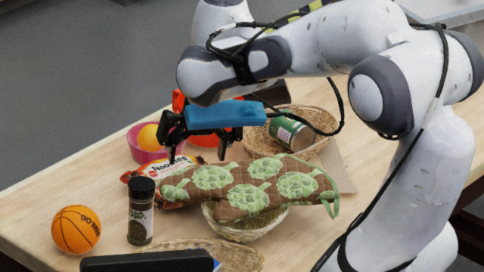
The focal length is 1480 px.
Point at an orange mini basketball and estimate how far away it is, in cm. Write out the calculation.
Pixel: (79, 232)
Opposite edges: (53, 240), (98, 218)
Size in pixels = sqrt((98 - 53)^2 + (240 - 218)^2) = 50 px
Physical size: about 8.7 cm
Depth = focal length * physical size / size in pixels = 1480 * 8.7 / 50 = 257.5 cm
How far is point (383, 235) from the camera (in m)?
2.162
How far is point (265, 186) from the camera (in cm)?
271.8
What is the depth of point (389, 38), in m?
2.096
